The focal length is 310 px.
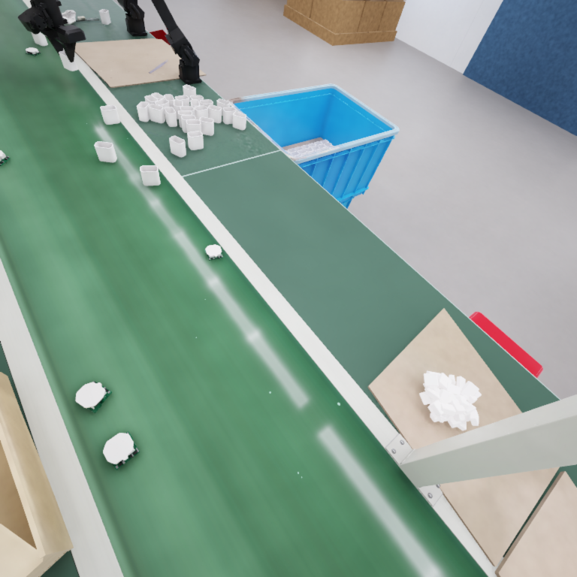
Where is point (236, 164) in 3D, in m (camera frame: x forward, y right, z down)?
(0.942, -0.157, -0.374)

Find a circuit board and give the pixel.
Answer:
(87, 397)

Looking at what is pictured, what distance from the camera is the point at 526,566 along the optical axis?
1.533 ft

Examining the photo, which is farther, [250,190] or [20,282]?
[250,190]

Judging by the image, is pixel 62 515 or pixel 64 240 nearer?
pixel 62 515

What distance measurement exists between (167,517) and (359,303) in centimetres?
51.6

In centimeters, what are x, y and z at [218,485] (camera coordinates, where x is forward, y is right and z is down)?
(46.9, -10.5, 29.6)

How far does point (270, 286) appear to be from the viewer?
2.290 feet

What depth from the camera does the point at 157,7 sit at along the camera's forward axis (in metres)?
0.987

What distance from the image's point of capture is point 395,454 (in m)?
0.533

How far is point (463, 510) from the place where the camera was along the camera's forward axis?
1.639 ft

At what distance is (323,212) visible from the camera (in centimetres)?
87.9

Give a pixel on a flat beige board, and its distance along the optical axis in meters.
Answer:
(110, 58), 1.185 meters

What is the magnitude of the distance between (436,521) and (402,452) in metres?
0.102

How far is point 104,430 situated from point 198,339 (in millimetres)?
202

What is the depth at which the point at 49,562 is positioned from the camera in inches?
14.74

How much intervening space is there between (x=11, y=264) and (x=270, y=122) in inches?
46.66

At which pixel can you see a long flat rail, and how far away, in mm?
(242, 258), 731 mm

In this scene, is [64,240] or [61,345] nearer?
[61,345]

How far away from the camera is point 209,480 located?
471 mm
